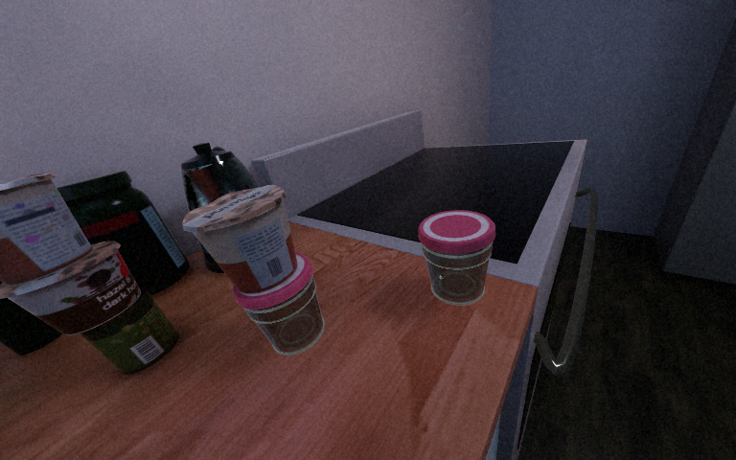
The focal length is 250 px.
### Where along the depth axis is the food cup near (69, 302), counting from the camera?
about 24.1 cm

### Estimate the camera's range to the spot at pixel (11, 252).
about 21.6 cm

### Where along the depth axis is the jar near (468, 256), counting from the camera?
about 25.0 cm

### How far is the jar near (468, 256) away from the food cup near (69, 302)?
about 39.4 cm

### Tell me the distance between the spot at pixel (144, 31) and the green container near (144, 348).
about 55.7 cm

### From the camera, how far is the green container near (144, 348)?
about 29.4 cm

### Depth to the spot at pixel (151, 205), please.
about 44.6 cm

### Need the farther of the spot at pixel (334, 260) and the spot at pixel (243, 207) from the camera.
the spot at pixel (334, 260)

